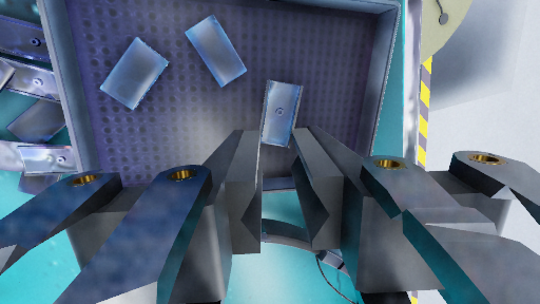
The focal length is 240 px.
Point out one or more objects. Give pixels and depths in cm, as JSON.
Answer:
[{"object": "loose cover", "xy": [127, 74], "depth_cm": 10.2}]

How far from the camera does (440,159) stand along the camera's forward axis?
1.261 m

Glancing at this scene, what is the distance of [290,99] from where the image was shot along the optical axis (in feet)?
0.335

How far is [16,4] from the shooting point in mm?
102

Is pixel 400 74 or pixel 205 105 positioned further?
pixel 400 74

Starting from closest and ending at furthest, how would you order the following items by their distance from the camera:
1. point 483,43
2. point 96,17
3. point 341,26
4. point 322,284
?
point 96,17, point 341,26, point 322,284, point 483,43

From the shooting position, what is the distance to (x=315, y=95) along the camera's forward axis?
0.130 meters

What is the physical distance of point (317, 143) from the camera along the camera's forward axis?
0.275 ft

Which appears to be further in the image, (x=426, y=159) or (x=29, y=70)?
(x=426, y=159)

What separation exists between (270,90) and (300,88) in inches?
0.49

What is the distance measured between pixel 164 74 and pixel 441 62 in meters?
1.322

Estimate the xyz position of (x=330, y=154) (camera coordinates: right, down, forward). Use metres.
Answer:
(0.018, 0.001, 0.070)

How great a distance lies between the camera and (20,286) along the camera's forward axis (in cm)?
14.2

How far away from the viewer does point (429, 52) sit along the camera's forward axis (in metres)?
0.645

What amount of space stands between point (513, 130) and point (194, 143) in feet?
6.051

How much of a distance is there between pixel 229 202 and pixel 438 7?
80.7cm

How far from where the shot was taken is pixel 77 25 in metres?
0.095

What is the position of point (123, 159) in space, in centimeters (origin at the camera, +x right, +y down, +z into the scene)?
(-7.2, 0.4, 11.6)
